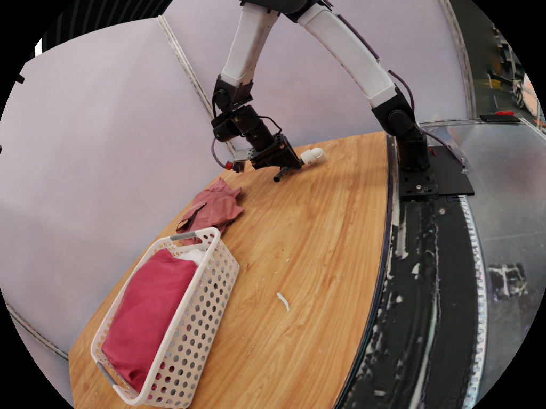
Query: How far away from the viewer does the white plastic basket at (233, 270) sit, in centimetres? Just the number.
Result: 30.3
Query: Is the white pipe fitting at (321, 157) in excess of 80 cm from the lens? Write 1 for yes and 0 for no.
Result: 0
Query: Please verify whether the lens is less than 80 cm from the dusty red cloth at (221, 211). Write 1 for yes and 0 for no.
Result: 1
Query: Depth reading at the spot at (422, 114), in centimetres? Just the number.
Result: 44.7
Query: What's the distance to the spot at (375, 398) from the camera position, in centimetres? Just the number.
Result: 9.7
Query: i need the depth for the spot at (193, 122)
Use centimetres. Just the number.
Result: 79.0
Query: Between the spot at (255, 202) and the spot at (397, 286), which is at greater depth?
Result: spot at (255, 202)
